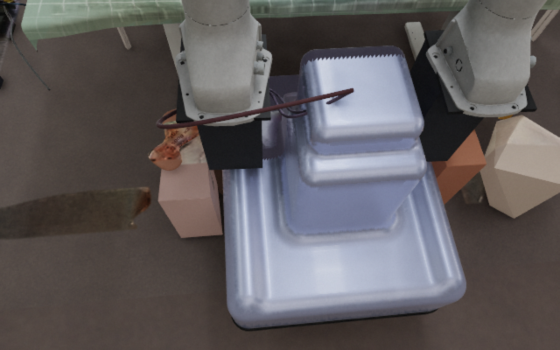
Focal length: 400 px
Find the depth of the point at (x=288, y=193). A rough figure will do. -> About 103 centimeters
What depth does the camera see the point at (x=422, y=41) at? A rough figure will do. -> About 178 centimeters
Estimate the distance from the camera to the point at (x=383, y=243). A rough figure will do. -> About 101 centimeters
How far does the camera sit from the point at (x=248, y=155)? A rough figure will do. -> About 100 centimeters
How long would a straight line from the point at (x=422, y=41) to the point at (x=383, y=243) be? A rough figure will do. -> About 114 centimeters
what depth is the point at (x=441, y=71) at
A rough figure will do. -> About 79 centimeters
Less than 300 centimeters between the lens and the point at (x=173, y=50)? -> Yes
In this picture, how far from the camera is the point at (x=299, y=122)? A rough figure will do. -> About 80 centimeters
